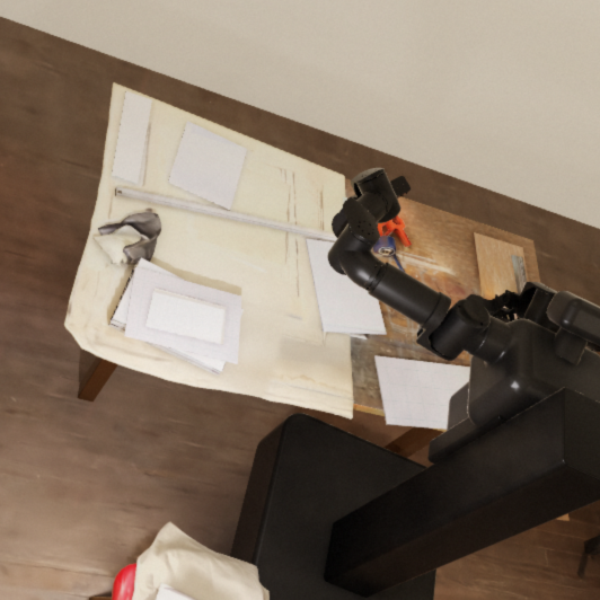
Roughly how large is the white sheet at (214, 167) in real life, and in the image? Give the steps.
Real span ≈ 20.0 cm
Edges: (177, 151), (238, 178)
Apparent span = √((238 - 177)² + (178 - 151)²) = 67 px
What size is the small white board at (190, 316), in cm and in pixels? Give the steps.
Real span ≈ 19.8 cm
Edges: (150, 307), (224, 325)
Apparent span = √((224 - 150)² + (325 - 307)²) = 76 px
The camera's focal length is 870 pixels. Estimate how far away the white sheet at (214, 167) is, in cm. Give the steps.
Depth = focal length × real span / apparent span = 870 × 20.0 / 67 = 259.7 cm
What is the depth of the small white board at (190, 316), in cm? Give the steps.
Depth = focal length × real span / apparent span = 870 × 19.8 / 76 = 226.7 cm
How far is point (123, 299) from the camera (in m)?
2.153
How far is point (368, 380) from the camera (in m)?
2.382
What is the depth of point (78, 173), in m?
3.275
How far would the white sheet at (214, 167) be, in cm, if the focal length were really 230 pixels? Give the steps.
Depth = focal length × real span / apparent span = 230 × 20.0 / 67 = 68.7 cm
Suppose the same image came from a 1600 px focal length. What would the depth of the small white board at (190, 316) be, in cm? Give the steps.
Depth = focal length × real span / apparent span = 1600 × 19.8 / 76 = 416.8 cm
